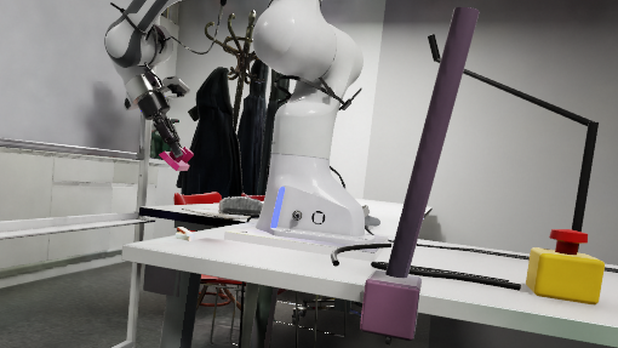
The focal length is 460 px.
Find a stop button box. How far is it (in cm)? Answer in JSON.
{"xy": [543, 278], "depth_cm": 56.4}
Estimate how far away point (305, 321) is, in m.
2.802
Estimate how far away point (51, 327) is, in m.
2.291
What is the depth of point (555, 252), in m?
0.580
